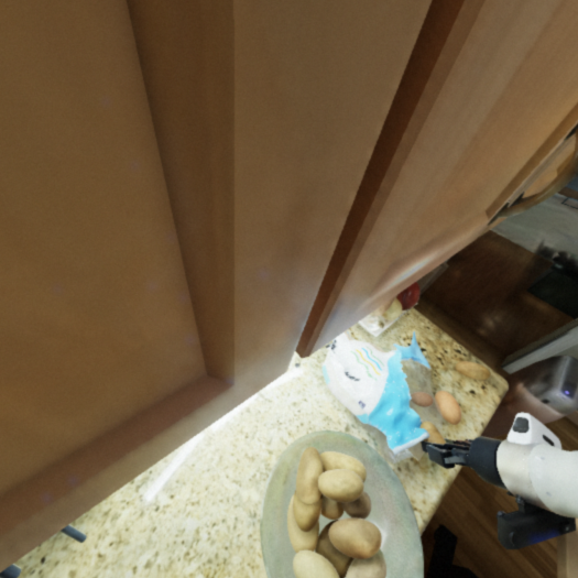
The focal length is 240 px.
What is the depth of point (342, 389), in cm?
62.5
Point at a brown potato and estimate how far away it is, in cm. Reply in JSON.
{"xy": [350, 535], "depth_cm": 42.2}
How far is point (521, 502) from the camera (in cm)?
36.7
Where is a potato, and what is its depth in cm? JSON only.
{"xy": [331, 484], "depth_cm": 45.3}
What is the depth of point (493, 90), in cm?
8.8
